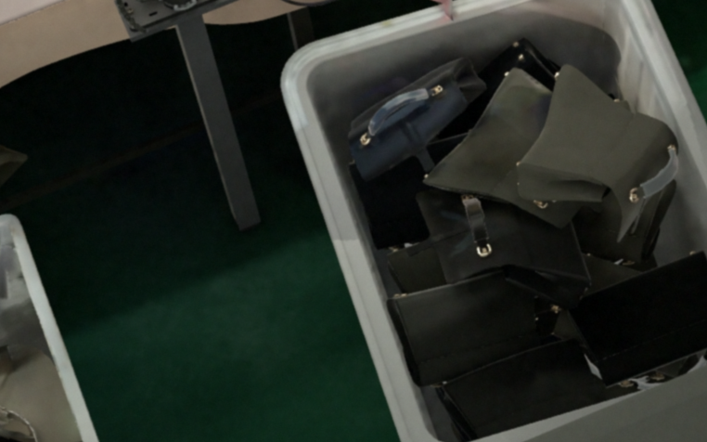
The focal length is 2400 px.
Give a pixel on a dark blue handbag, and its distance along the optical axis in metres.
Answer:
(377, 131), 4.071 metres

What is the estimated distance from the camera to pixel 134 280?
4601mm

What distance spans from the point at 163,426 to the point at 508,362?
78.8 cm

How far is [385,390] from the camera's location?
12.401 feet

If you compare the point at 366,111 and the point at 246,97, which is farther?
the point at 246,97

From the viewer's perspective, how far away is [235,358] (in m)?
4.497

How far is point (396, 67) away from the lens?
13.668 ft

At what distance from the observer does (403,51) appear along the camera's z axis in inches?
162.84

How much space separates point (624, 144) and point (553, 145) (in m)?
0.119

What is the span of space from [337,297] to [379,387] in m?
0.207

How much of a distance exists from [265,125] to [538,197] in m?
0.986

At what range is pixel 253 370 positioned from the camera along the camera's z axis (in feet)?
14.700

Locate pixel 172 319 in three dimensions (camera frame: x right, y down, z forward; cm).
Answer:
(-34.3, 18.7, 455.1)

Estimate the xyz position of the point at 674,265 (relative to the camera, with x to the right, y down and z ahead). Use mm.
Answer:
(527, 72, 3938)

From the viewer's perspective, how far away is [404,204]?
4.119 m

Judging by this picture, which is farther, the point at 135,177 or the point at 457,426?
the point at 135,177

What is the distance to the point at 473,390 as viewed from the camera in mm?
3939

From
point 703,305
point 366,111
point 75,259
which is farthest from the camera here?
point 75,259
